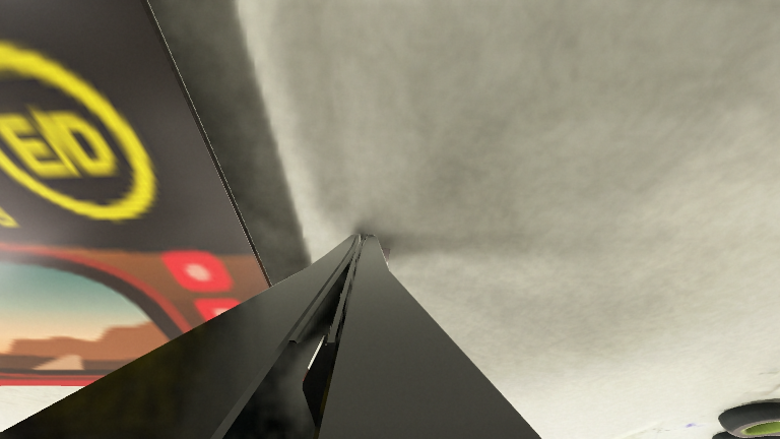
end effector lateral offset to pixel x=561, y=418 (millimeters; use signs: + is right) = +130
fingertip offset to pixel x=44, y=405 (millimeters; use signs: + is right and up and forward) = [-241, -154, +14]
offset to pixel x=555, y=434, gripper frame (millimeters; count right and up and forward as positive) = [+136, -183, +7]
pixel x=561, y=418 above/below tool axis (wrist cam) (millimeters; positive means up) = -152
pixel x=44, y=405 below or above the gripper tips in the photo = below
